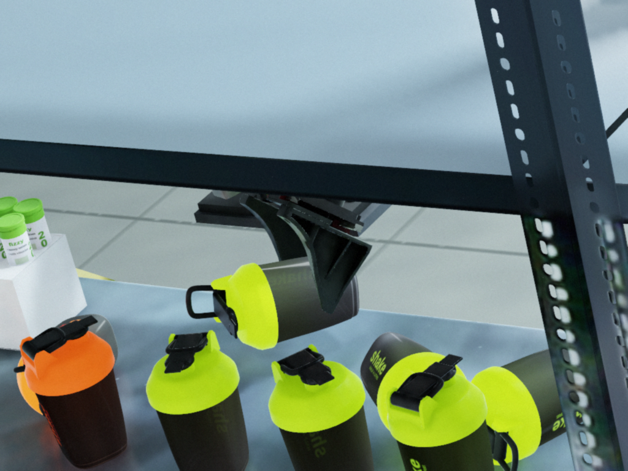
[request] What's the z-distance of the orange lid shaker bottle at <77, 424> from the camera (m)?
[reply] 2.34m
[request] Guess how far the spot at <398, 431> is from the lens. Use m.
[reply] 2.11m
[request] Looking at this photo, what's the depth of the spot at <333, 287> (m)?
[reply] 2.43m
